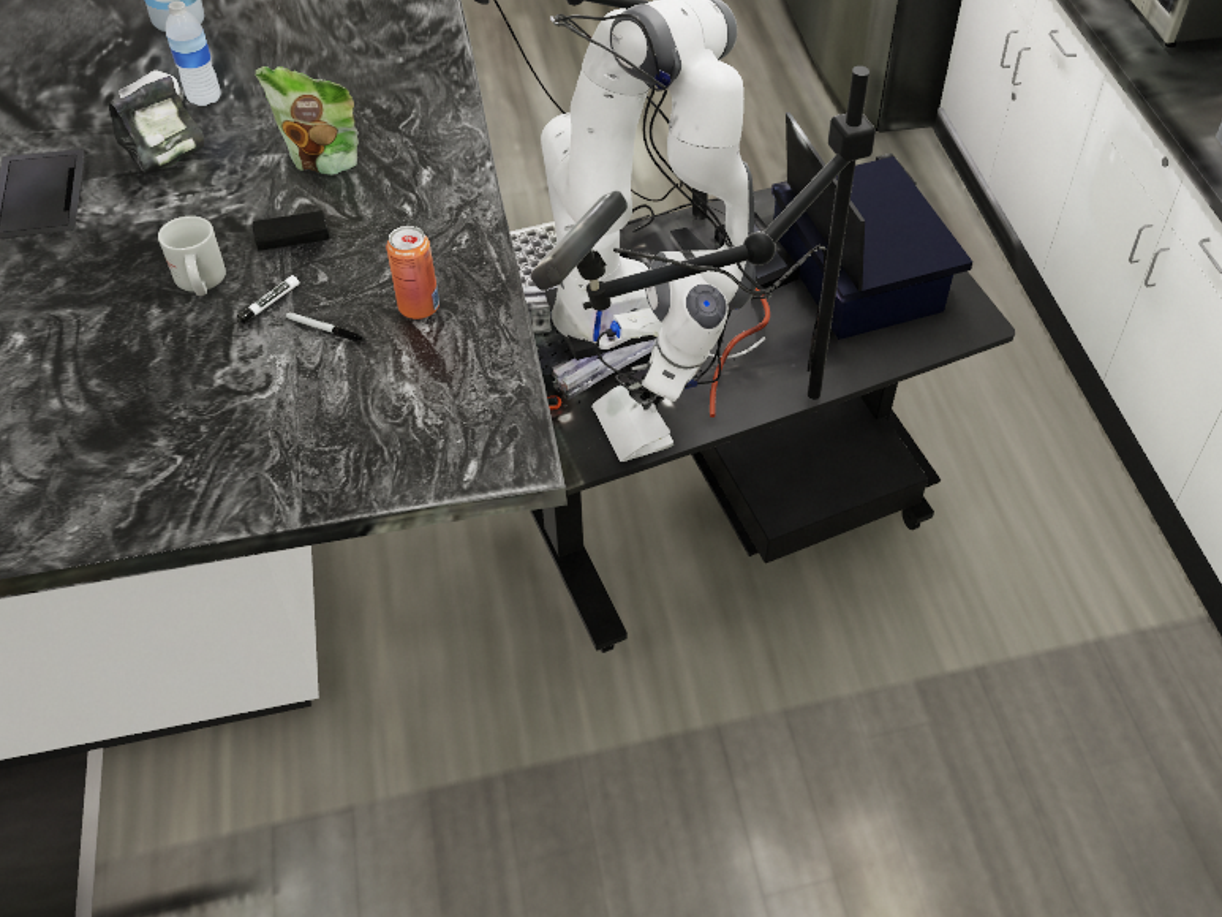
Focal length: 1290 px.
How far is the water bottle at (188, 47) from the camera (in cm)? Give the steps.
Physical span ≈ 20.3 cm
Opposite edges: (176, 1), (205, 105)
Span in the image = √((205 − 176)² + (105 − 1)²) = 108 px
Depth = focal length × physical span ÷ span in the image = 1290 × 20.3 ÷ 108 = 242.5 cm
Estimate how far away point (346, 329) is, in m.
2.089
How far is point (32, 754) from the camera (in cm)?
262.5
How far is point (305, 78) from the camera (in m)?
2.217
